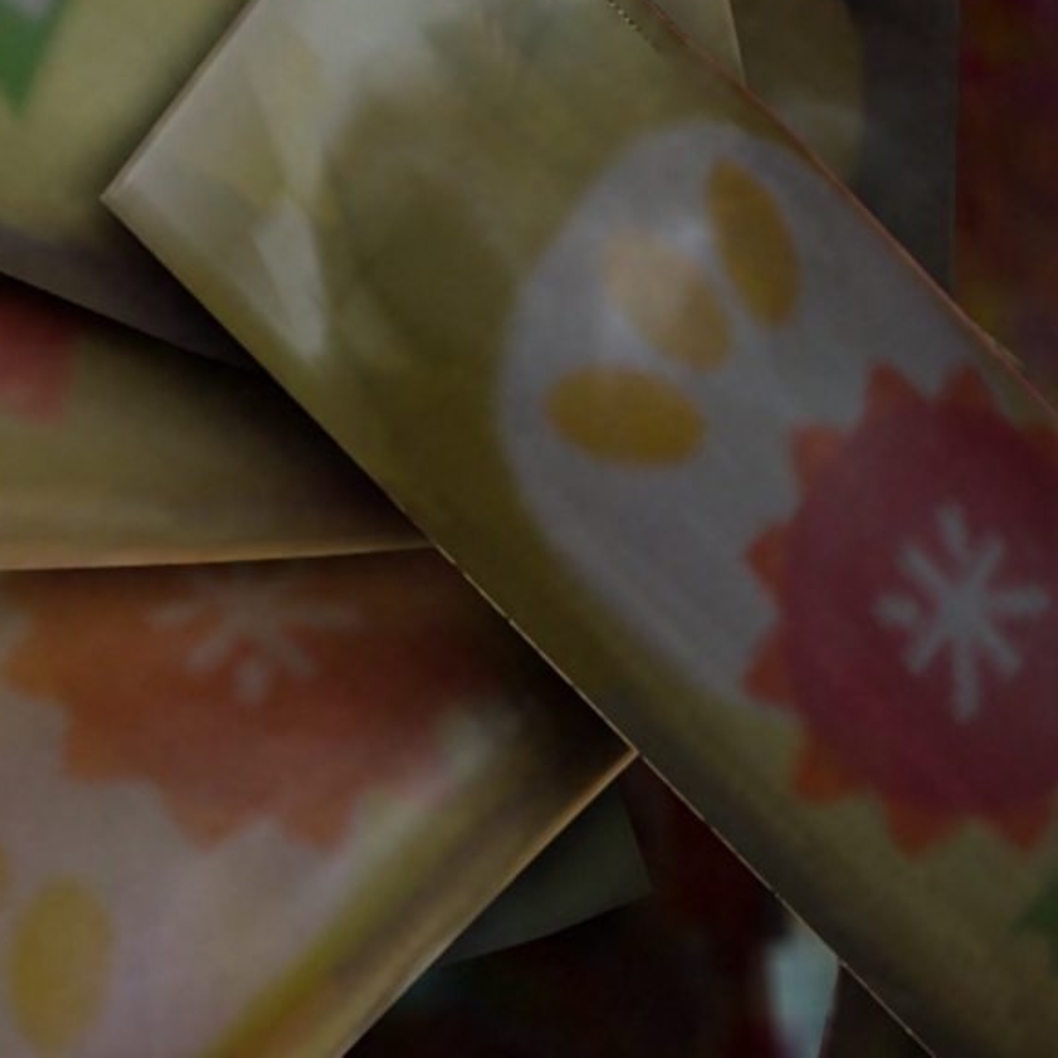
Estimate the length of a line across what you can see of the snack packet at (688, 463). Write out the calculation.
Physical size ≈ 3.5 cm
Edge pixels: (518, 629), (906, 252)
Size in pixels = sqrt((906 - 518)^2 + (629 - 252)^2) = 541 px
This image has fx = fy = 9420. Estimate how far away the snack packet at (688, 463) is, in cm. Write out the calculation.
Distance from the camera = focal length * physical size / size in pixels = 9420 * 3.5 / 541 = 60.9 cm
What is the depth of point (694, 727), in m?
0.580
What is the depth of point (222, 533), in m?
0.587
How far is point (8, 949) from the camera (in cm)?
58.7
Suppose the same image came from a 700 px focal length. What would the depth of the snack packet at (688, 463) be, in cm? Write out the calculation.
Distance from the camera = focal length * physical size / size in pixels = 700 * 3.5 / 541 = 4.5 cm
